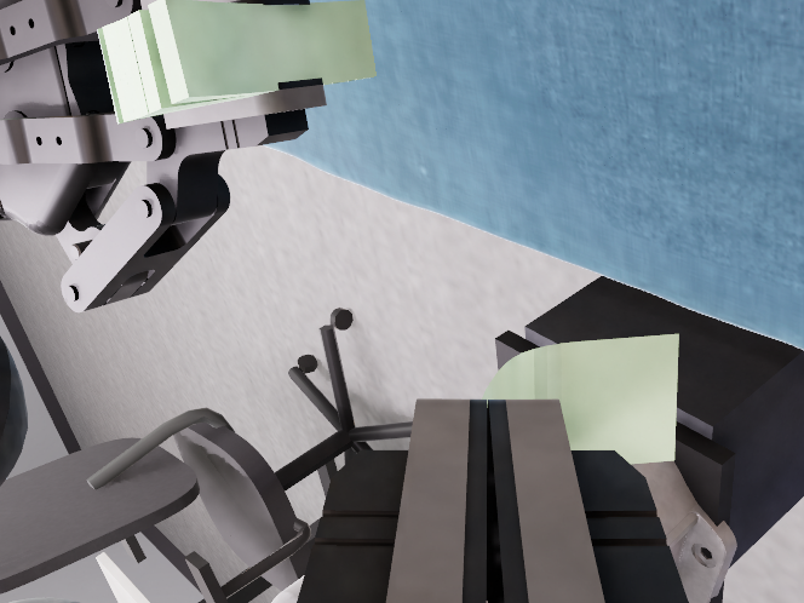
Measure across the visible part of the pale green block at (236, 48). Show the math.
Actual span ≈ 2.0 cm
Opposite edges: (228, 2), (246, 97)
Apparent span = √((246 - 228)² + (97 - 2)²) = 97 px
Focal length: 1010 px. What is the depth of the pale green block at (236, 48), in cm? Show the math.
Distance = focal length · actual span / apparent span = 1010 · 2.0 / 97 = 20.8 cm
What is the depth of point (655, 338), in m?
0.129
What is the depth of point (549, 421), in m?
0.090
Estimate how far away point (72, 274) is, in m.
0.293
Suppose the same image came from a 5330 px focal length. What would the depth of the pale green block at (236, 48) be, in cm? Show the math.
Distance = focal length · actual span / apparent span = 5330 · 2.0 / 97 = 109.9 cm
